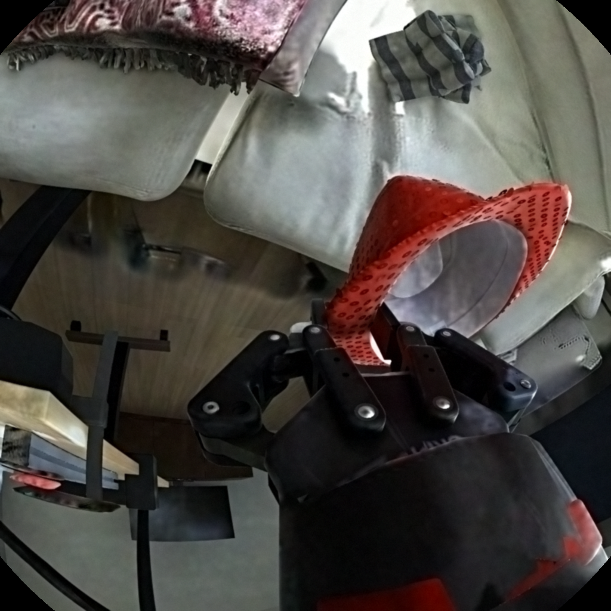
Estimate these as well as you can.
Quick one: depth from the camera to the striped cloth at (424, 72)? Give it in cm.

Maybe 23 centimetres.

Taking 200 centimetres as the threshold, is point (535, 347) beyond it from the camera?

no

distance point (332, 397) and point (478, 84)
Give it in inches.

18 inches

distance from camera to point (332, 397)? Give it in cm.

8 centimetres from the camera.

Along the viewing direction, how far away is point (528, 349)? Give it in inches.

Its depth is about 48 inches.

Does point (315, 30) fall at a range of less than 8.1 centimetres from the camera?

no

